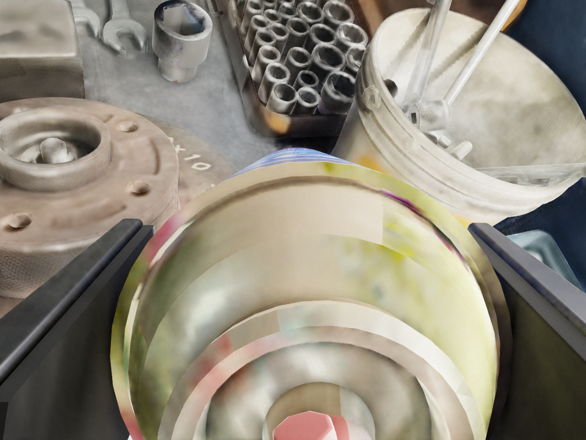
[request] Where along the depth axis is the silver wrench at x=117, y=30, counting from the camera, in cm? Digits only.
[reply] 49.1
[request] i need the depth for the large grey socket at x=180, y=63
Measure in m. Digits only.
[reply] 0.461
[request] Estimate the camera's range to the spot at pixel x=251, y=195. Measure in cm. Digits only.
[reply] 6.3
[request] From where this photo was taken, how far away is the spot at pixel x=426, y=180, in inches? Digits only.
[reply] 12.9
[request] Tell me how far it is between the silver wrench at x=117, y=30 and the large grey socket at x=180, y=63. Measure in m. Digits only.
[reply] 0.088
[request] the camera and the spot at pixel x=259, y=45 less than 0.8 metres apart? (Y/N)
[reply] Y
